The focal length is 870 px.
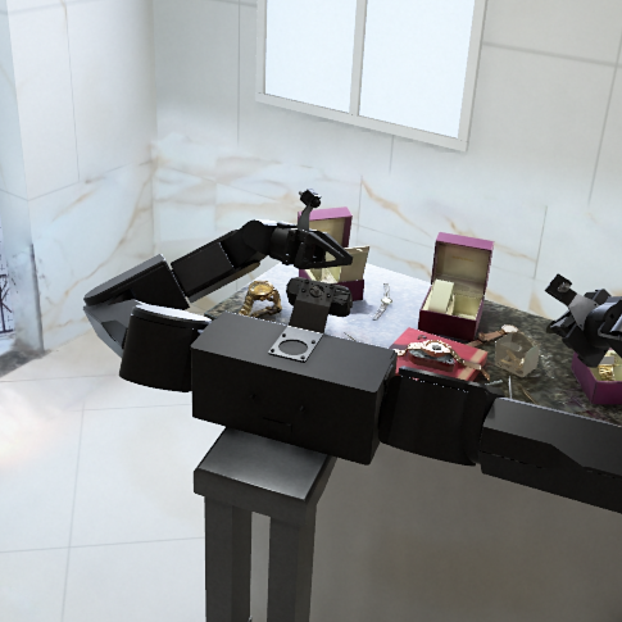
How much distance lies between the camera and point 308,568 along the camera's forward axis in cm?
123.1

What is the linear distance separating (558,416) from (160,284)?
2.525 ft

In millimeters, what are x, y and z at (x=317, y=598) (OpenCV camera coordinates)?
(13, 687, 2143)

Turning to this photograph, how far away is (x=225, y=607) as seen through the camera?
4.106 ft

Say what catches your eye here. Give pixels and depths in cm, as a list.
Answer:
- purple watch box (455,252): 178.5 cm
- gold chronograph watch (260,291): 172.5 cm
- clear plastic case (514,346): 167.1 cm

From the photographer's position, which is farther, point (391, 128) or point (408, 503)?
point (391, 128)

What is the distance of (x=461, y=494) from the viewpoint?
1772mm

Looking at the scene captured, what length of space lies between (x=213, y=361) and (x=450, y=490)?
0.792 m

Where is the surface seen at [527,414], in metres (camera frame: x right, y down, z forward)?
(0.261, 0.125, 1.082)

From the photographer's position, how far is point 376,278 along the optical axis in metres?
1.929

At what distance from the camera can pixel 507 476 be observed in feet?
3.576

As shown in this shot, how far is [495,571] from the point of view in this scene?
5.926ft

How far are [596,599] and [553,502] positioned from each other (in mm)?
209

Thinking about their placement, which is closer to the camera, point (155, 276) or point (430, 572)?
point (155, 276)

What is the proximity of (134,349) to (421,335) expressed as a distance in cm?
65.4

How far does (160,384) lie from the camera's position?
1.211m

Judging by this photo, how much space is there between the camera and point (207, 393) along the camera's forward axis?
3.927 feet

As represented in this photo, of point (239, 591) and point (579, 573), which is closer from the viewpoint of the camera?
point (239, 591)
